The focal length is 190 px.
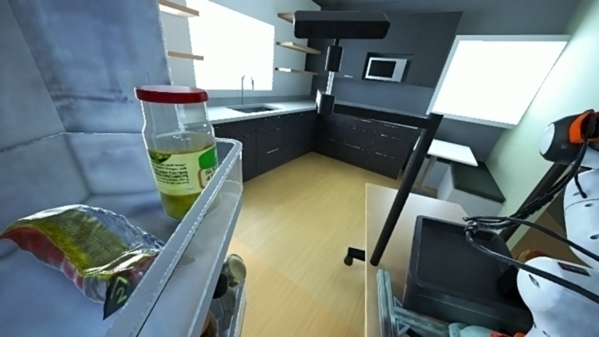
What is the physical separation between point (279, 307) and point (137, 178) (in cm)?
132.6

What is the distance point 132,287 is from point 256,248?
1643 millimetres

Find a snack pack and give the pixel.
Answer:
(107,277)

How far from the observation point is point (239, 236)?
1740 mm

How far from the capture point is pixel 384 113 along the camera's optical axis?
0.557 meters

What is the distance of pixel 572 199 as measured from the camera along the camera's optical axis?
39.5 cm

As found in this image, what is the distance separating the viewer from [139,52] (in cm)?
22.7

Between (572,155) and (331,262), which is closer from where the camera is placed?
(572,155)

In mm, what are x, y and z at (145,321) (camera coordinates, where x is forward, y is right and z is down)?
(81, -65, 65)

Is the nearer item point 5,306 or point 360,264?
point 5,306

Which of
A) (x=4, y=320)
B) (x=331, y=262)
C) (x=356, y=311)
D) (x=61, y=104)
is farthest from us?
(x=331, y=262)

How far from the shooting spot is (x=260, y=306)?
1.247 meters

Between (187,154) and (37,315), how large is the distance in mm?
164

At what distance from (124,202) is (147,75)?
7.02 inches

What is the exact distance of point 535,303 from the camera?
310 mm

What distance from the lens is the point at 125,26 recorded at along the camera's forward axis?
0.706 feet

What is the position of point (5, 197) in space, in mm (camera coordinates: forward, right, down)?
(185, -287, 29)

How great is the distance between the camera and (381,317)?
589 millimetres
